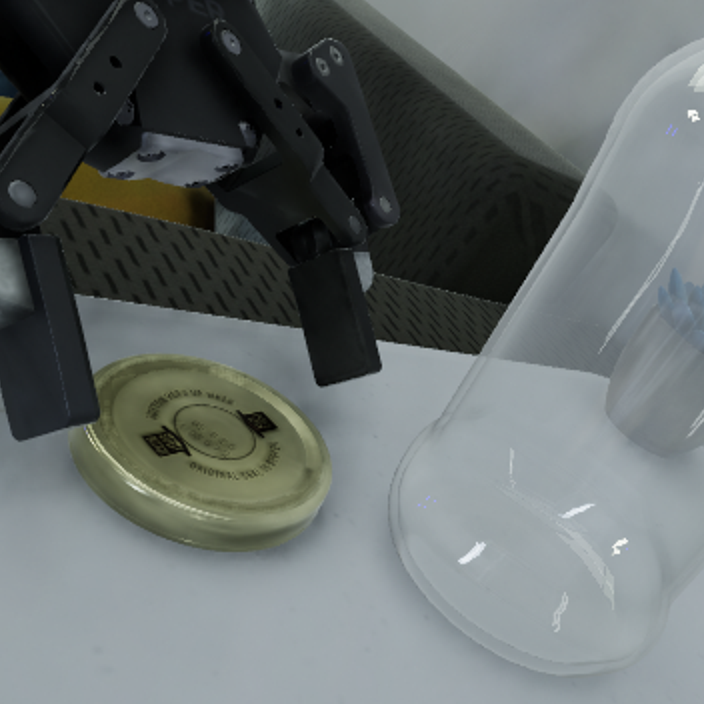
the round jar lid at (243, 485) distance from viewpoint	19.2 centimetres
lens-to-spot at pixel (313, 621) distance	17.8 centimetres
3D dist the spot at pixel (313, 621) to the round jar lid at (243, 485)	3.7 centimetres
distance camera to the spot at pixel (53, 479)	18.2 centimetres
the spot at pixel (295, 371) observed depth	26.9 centimetres
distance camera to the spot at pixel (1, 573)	15.6 centimetres
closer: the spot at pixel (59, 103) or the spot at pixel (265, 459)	the spot at pixel (59, 103)
